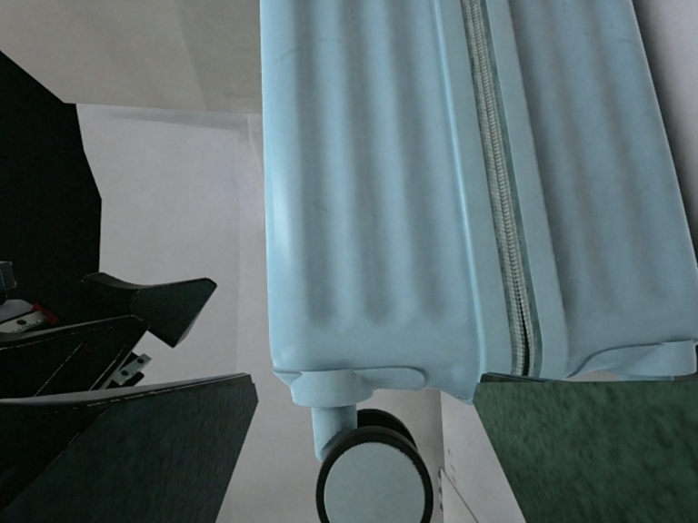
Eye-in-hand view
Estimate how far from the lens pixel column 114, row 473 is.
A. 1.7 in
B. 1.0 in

A

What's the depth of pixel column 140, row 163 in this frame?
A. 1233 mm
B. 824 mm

B

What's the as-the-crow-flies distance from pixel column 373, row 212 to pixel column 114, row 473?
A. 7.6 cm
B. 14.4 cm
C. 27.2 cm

B

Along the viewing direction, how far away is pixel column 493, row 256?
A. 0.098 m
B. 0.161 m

B

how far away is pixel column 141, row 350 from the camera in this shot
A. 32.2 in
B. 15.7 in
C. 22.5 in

A

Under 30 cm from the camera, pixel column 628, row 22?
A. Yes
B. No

A

